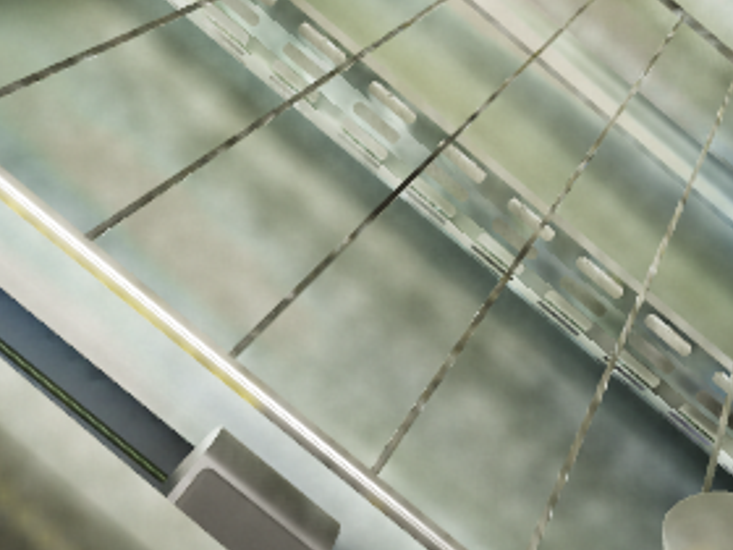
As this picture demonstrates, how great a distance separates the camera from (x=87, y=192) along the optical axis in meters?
0.181

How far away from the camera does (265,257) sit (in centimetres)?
19.1

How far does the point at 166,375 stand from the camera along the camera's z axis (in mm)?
158

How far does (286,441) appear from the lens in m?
0.163

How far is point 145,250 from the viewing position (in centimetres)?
17.9

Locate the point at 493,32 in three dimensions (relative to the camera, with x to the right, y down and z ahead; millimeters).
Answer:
(44, -84, 265)

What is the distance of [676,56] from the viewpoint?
277 millimetres

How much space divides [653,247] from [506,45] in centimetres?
8.6

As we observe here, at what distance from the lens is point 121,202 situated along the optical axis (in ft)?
0.602

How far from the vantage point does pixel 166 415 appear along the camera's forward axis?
15.4cm

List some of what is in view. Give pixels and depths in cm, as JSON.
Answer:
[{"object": "oven wire rack", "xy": [9, 189], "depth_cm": 12.1}]

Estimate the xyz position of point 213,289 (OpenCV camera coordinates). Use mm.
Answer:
(-31, 2, 181)

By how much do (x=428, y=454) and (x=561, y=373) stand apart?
1.90 inches
